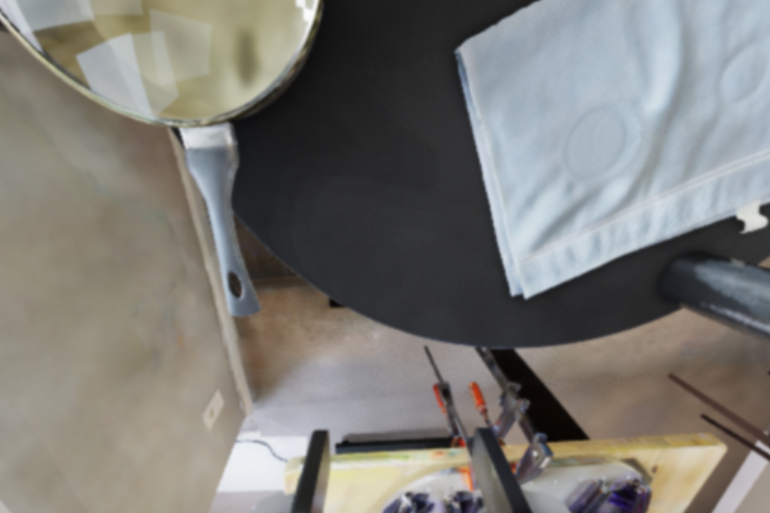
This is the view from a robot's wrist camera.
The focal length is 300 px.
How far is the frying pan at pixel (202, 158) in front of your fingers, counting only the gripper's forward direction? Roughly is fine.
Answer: ~8 inches
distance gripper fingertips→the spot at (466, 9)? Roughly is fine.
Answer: ~16 inches
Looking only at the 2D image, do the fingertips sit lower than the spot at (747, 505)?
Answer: no
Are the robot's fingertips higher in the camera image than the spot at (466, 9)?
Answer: no
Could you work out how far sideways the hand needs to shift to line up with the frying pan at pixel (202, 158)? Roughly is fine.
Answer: 7 inches to the left
